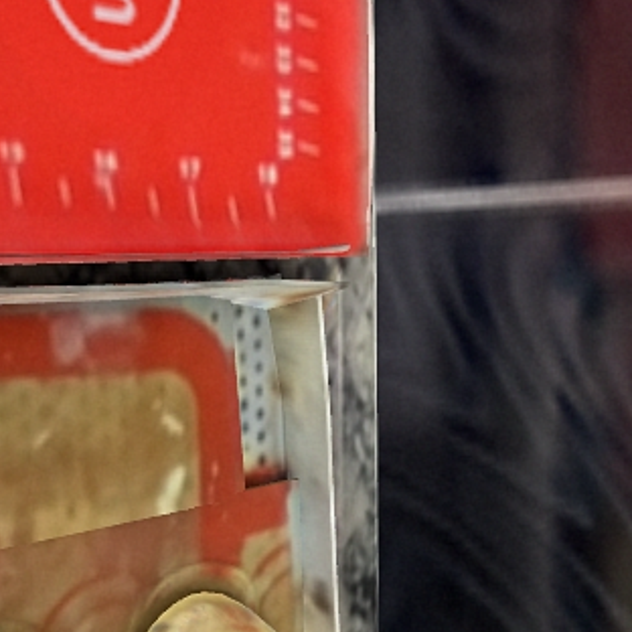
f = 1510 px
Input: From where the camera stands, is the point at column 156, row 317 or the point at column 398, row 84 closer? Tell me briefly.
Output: Should be the point at column 156, row 317.
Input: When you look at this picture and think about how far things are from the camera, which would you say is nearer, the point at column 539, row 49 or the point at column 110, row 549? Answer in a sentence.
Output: Pretty sure it's the point at column 110, row 549.
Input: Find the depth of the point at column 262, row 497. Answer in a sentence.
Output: The point at column 262, row 497 sits about 35.8cm away.
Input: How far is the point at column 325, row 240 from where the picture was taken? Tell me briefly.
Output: Estimated at 36.6cm.
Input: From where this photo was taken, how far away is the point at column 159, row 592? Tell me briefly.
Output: Close to 33.3cm.
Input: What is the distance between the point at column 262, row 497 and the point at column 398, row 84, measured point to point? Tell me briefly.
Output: Approximately 13.6cm.
